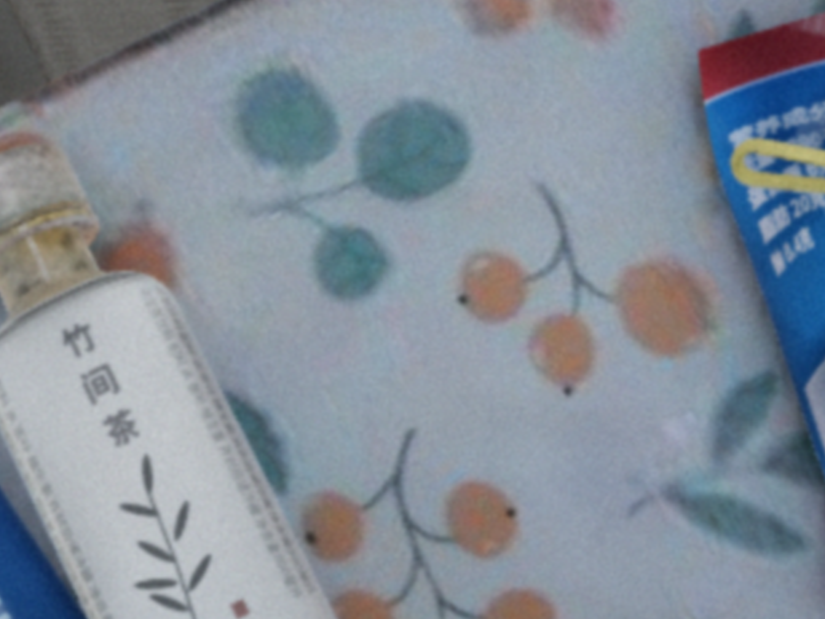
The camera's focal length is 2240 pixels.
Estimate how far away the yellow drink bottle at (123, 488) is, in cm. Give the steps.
True span ≈ 6.0 cm
Endpoints: (45, 528), (241, 430)
Span in the image = √((241 − 45)² + (528 − 430)²) = 219 px
Distance from the camera = focal length × true span / span in the image = 2240 × 6.0 / 219 = 61.4 cm
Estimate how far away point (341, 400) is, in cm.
66.5
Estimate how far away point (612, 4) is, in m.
0.687
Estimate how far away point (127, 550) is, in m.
0.599
